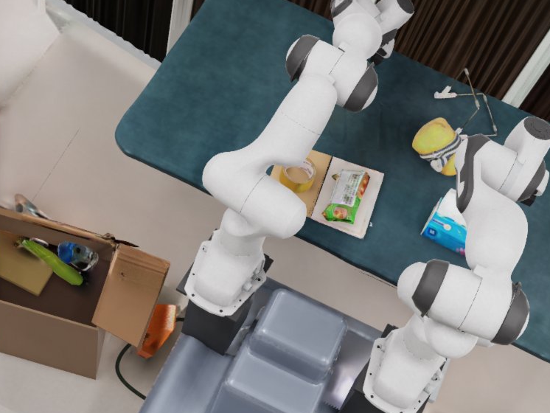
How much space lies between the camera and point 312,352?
236.2 cm

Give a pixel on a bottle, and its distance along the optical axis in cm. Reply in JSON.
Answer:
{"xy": [74, 257], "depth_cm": 284.4}

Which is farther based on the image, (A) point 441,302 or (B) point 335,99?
(B) point 335,99

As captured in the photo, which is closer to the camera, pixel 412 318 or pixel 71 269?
pixel 412 318

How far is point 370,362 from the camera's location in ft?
7.86

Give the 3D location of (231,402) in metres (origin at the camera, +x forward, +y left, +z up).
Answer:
(2.462, 0.111, -0.497)

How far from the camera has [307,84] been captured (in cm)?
210.8

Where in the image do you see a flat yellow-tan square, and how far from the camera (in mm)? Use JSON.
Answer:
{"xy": [17, 255], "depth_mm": 2869}

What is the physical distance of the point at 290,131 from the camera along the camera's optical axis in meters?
2.11

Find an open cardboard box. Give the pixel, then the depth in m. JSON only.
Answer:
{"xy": [125, 282], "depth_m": 2.777}

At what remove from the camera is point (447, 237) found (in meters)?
2.58

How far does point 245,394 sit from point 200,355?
1.255ft

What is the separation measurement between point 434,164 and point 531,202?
50.2 cm

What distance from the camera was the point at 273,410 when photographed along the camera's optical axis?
7.865ft

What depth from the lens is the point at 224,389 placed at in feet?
7.94

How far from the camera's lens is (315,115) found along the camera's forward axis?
2.11 m

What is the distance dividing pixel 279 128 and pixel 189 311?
0.74 metres

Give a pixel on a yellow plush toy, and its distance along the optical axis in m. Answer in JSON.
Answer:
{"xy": [438, 132], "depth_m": 2.683}

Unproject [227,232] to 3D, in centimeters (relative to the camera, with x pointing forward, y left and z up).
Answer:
(227.5, 11.1, -6.1)

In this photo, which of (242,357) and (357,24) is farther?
(242,357)

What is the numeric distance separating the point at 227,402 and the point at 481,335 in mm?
883
